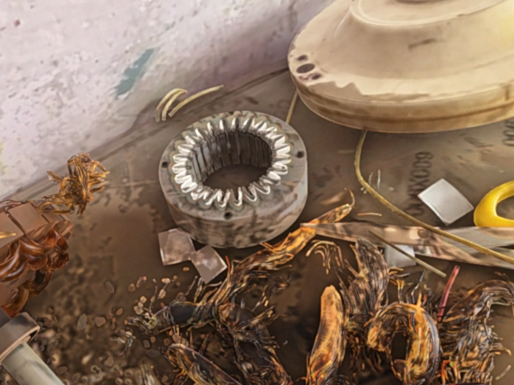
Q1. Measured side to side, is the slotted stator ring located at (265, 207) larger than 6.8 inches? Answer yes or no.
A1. No

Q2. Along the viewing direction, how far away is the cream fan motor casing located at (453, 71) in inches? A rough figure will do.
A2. 11

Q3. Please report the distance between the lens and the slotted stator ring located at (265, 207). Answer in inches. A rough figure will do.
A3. 12

